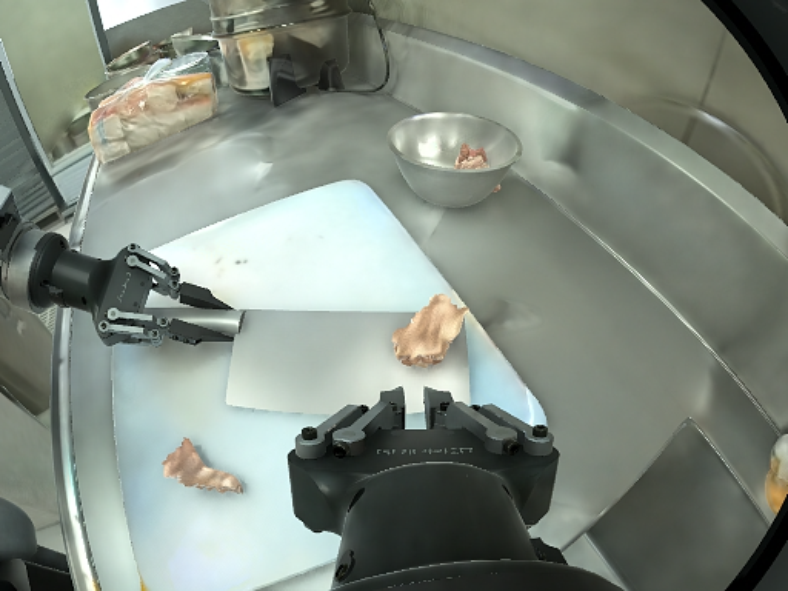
Work out how much the end effector should move sideways and vertically to point at the steel bowl at (424, 156). right 1.2 in / up 9.5 in
In the approach direction, what's the distance between the fingertips and the steel bowl at (424, 156)? ~11.6 in
Should the TCP slide left or right to align with point (724, 242)? right
